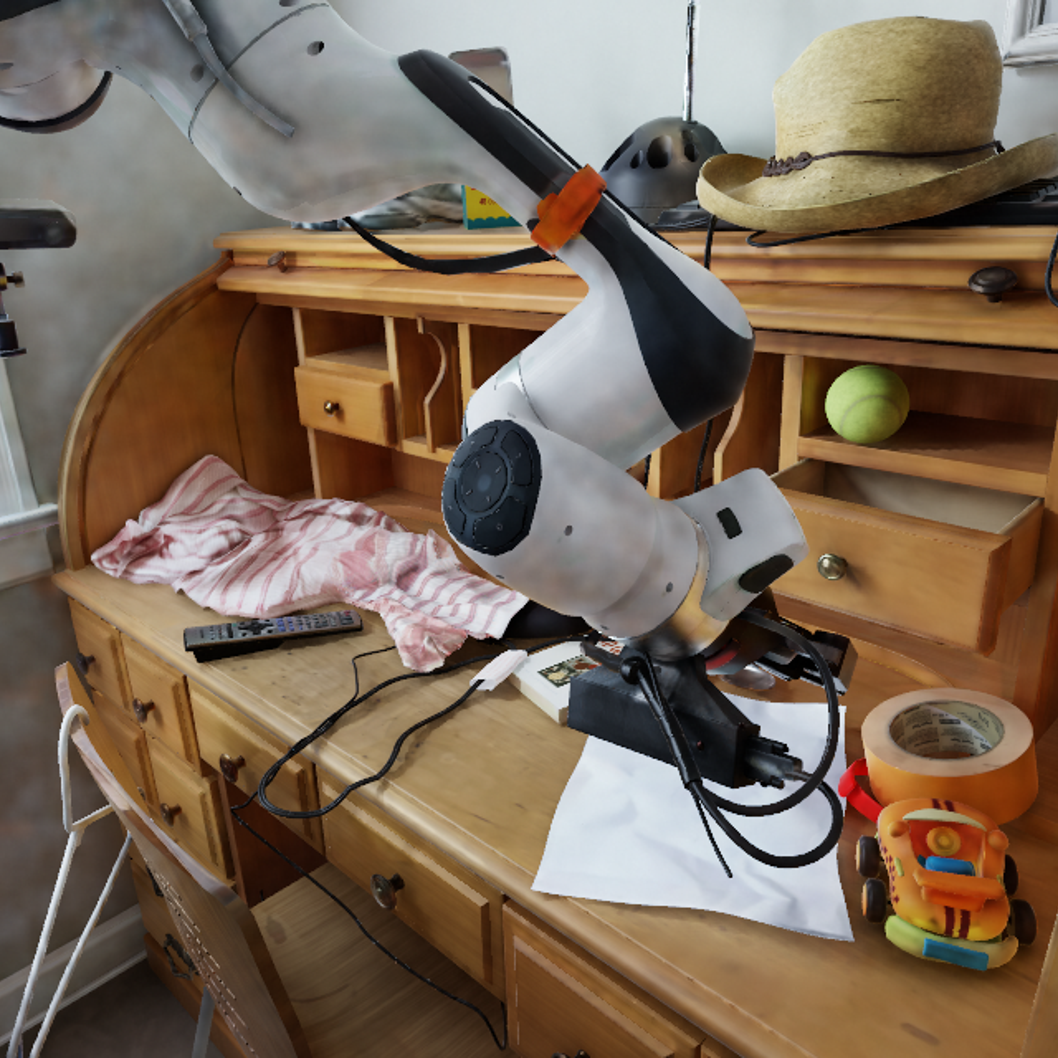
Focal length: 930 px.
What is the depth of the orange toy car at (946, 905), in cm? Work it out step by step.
Real size ≈ 10.8 cm
Edges: (907, 800), (969, 966)
Apparent size = sqrt((969 - 907)^2 + (966 - 800)^2) = 177 px
Depth = focal length * real size / apparent size = 930 * 10.8 / 177 = 56.7 cm
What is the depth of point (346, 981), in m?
1.05
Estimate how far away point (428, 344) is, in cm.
121.9
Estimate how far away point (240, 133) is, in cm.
49.4
